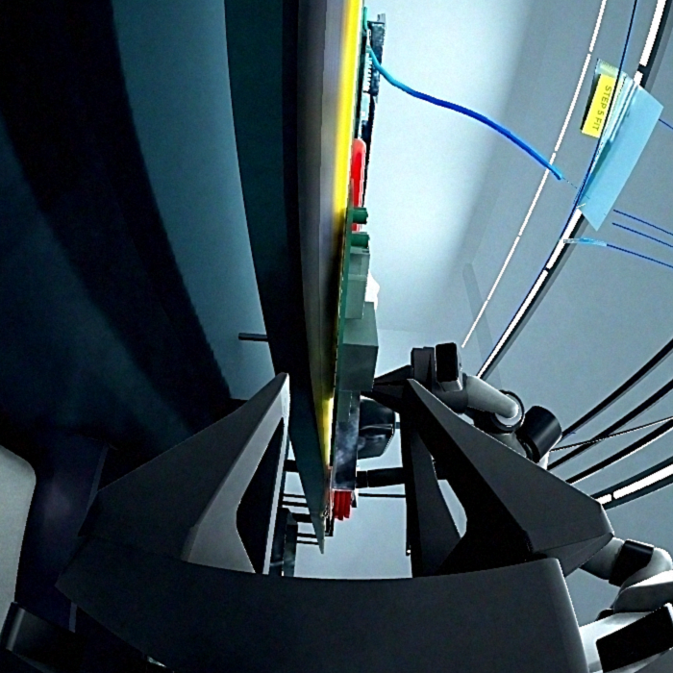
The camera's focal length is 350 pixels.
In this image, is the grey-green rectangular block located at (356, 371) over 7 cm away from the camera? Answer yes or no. yes
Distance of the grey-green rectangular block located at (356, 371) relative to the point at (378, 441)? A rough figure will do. 86 cm
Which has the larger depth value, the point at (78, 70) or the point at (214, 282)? the point at (214, 282)
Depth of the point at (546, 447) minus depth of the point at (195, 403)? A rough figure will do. -137 cm
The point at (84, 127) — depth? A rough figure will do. 66 cm
